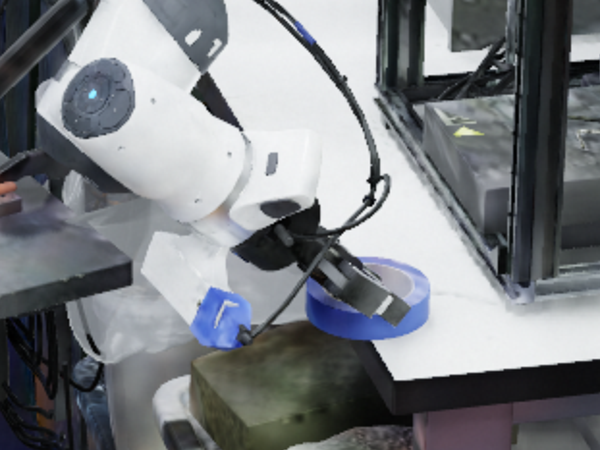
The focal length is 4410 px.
<question>What distance separates pixel column 359, row 76 from the camera?
[A] 13 feet
[B] 19 feet
[C] 9 feet</question>
<answer>A</answer>
<question>What is the direct line distance between pixel column 182, row 358 and pixel column 348, row 172?
[A] 3 feet
[B] 2 feet
[C] 1 foot</question>
<answer>B</answer>
<question>Please tell me the depth of pixel column 31, row 84 as seen from the camera.
[A] 10 feet
[B] 17 feet</question>
<answer>B</answer>
<question>Of pixel column 182, row 358 and pixel column 591, row 265, which one is farther from the camera?
[A] pixel column 591, row 265
[B] pixel column 182, row 358</question>
<answer>B</answer>
<question>What's the depth of pixel column 184, row 29 in this frame?
[A] 21 feet
[B] 40 feet
[C] 11 feet
[D] 6 feet</question>
<answer>C</answer>
<question>Find the distance between pixel column 31, row 84 and pixel column 591, row 265.
[A] 5 feet
[B] 9 feet</question>
<answer>A</answer>
<question>i need the depth for pixel column 521, row 394
[A] 22 feet
[B] 6 feet
[C] 12 feet
[D] 42 feet</question>
<answer>C</answer>
<question>Depth of pixel column 348, row 172 from the viewer?
[A] 13 feet
[B] 24 feet
[C] 7 feet
[D] 3 feet</question>
<answer>A</answer>
